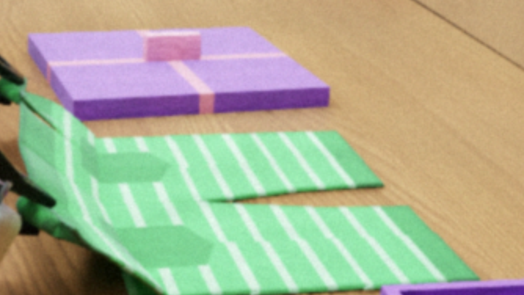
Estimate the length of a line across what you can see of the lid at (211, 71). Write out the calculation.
Real span: about 25.7 cm
Endpoints: (45, 77), (307, 69)
Apparent span = sqrt((307 - 45)^2 + (77 - 69)^2) = 262 px
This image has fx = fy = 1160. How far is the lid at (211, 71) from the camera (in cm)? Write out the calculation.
Distance from the camera = focal length * real span / apparent span = 1160 * 25.7 / 262 = 113.8 cm
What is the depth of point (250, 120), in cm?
105.9
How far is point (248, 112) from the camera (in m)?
1.080
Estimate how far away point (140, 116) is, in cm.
104.4
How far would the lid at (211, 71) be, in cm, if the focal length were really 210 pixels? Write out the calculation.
Distance from the camera = focal length * real span / apparent span = 210 * 25.7 / 262 = 20.6 cm
